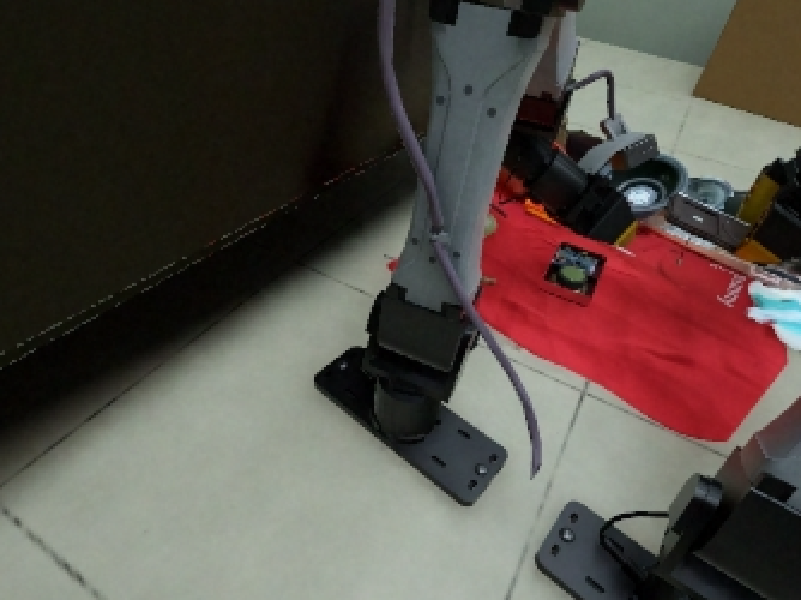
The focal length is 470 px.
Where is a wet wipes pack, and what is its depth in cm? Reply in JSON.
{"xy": [787, 310], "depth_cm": 62.0}
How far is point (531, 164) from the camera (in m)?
0.530
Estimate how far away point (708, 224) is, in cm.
52.2
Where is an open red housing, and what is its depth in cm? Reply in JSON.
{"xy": [579, 258], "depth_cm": 68.3}
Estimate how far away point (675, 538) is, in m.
0.301
